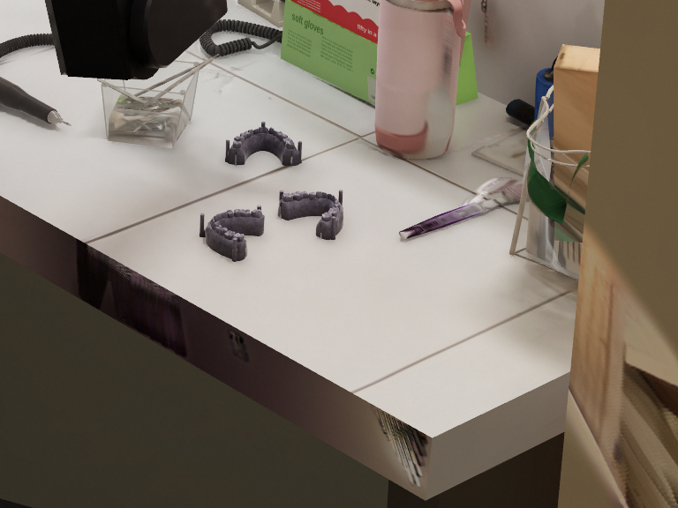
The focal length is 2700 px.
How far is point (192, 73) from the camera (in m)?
3.044
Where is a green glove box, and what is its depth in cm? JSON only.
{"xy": [329, 44], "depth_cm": 318.2}
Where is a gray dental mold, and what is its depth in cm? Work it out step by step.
Pixel: (282, 145)
Edge pixels: (226, 142), (301, 144)
Span in the image = √((301 − 226)² + (144 − 142)²) = 75 px
True span ≈ 8.4 cm
Depth = focal length × true span ÷ span in the image = 2700 × 8.4 ÷ 75 = 302.4 cm
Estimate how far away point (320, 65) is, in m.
3.207
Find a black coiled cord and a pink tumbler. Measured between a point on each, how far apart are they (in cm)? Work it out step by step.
Black coiled cord: pixel (218, 49), depth ≈ 324.9 cm
Pink tumbler: pixel (433, 75), depth ≈ 297.8 cm
Difference across the image ≈ 25.4 cm
Depth difference = 324.9 − 297.8 = 27.1 cm
Total distance = √(difference across the image² + depth difference²) = √(25.4² + 27.1²) = 37.1 cm
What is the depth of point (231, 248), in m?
2.794
